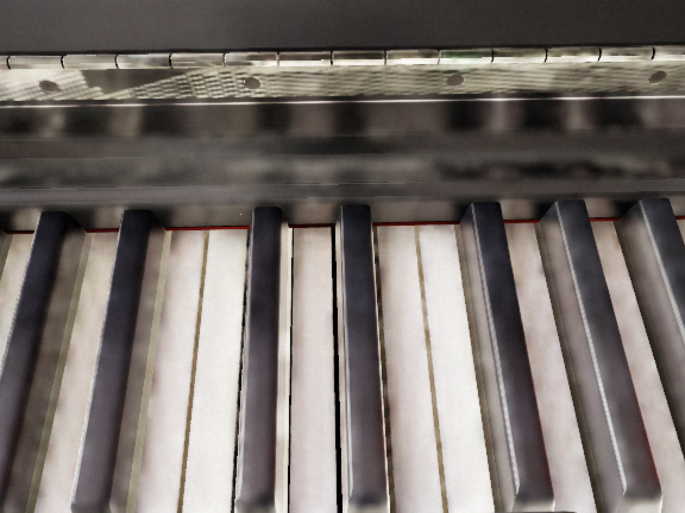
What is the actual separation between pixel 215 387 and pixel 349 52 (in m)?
0.10

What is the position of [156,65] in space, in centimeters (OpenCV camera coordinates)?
(-4.4, -4.5, 13.7)

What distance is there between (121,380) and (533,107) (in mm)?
137

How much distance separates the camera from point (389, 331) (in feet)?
0.59

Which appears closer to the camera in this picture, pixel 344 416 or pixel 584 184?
pixel 344 416

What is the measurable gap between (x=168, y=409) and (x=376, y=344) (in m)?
0.06

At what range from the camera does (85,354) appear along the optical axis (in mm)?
176

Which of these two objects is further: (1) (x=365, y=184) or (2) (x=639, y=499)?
(1) (x=365, y=184)

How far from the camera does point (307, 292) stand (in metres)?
0.19

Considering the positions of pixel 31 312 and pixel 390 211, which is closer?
pixel 31 312

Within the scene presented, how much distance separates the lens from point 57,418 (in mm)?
166

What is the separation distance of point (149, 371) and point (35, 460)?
3.8cm

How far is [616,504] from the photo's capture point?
150 millimetres

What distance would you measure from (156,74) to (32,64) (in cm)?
2.8

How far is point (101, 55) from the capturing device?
0.451ft

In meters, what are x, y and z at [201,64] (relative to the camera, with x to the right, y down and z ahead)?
(-0.033, -0.045, 0.138)

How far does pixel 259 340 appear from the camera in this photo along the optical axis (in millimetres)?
164

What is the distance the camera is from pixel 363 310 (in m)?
0.17

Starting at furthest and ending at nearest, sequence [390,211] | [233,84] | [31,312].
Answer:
[390,211], [31,312], [233,84]

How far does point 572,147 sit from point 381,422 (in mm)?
99

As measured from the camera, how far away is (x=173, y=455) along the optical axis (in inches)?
6.36

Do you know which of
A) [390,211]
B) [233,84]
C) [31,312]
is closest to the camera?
[233,84]

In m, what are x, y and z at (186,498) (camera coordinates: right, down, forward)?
(-0.042, 0.065, 0.156)
